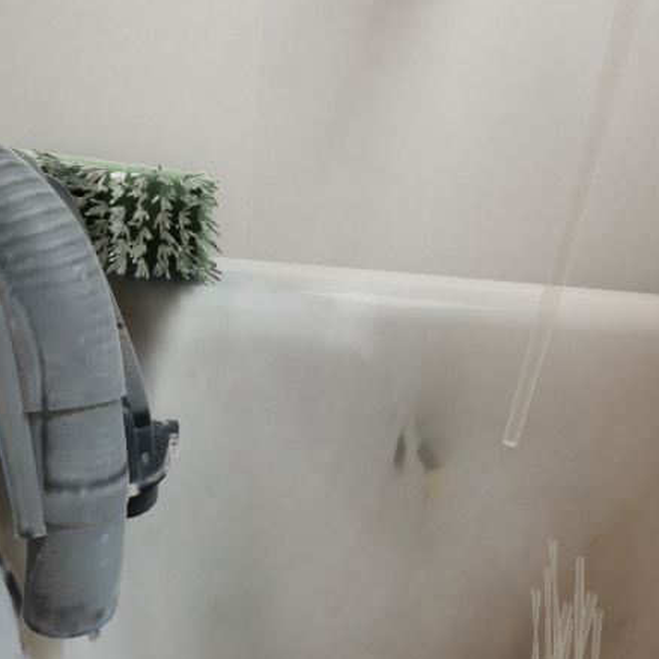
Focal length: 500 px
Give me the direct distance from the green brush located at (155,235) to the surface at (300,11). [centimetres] 12.6 cm or so.
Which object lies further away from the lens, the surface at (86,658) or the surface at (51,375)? The surface at (86,658) is further away.
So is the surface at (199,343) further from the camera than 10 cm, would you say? yes
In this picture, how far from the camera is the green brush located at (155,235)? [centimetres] It's about 19.6 cm away.
